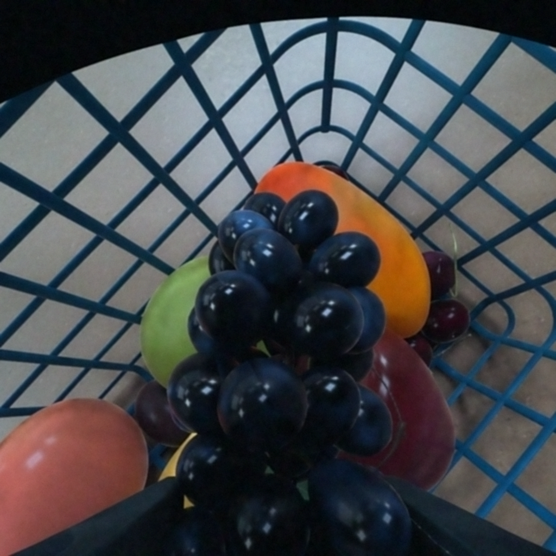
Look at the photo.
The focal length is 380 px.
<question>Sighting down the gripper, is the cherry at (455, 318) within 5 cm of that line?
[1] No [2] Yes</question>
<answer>[1]</answer>
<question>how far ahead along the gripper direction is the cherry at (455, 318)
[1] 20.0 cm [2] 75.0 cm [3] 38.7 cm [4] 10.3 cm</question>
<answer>[4]</answer>
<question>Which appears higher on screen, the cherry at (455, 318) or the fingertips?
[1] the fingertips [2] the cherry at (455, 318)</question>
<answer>[2]</answer>
